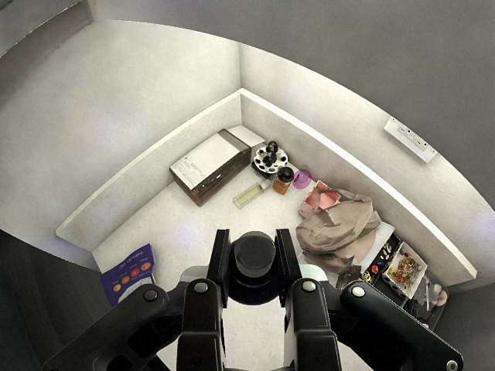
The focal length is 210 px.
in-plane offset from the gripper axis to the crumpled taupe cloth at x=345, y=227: 0.179 m to the right, then 0.142 m down.
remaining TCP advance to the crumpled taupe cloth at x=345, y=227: 0.209 m.
